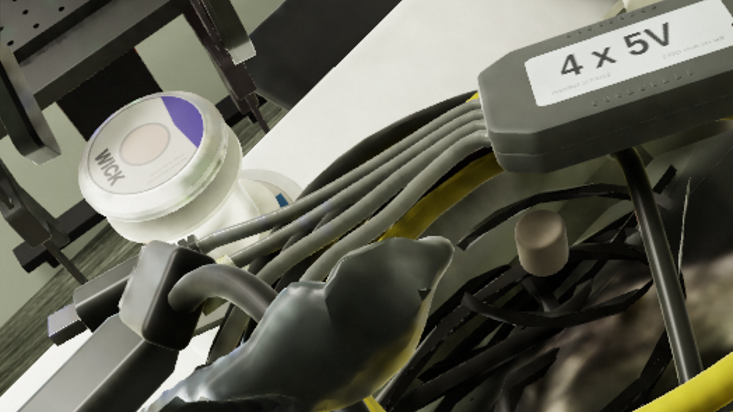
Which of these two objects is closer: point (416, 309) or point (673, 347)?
point (416, 309)

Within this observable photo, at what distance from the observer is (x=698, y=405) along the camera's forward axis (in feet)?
0.40

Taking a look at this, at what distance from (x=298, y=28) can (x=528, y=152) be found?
157.9 centimetres

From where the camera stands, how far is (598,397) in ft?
0.68

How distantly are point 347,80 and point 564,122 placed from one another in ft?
0.73

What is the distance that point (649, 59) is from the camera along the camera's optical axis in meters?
0.18

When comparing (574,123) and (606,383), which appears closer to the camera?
(574,123)

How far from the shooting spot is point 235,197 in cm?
30.2

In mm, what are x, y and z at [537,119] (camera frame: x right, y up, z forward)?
(29, 15, 177)

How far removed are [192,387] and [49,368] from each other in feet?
0.88

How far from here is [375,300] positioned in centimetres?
9.2

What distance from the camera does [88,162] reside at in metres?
0.29

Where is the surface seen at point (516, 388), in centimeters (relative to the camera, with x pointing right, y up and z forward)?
(3.0, -3.7, 21.3)

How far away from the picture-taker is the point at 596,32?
192mm

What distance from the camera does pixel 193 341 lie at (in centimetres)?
31.2

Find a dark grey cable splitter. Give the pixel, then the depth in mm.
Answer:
[693,66], 173 mm

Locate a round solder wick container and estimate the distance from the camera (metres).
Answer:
(126, 154), 0.291 metres

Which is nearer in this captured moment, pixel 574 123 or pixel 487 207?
pixel 574 123

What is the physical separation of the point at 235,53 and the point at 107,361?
0.454 ft
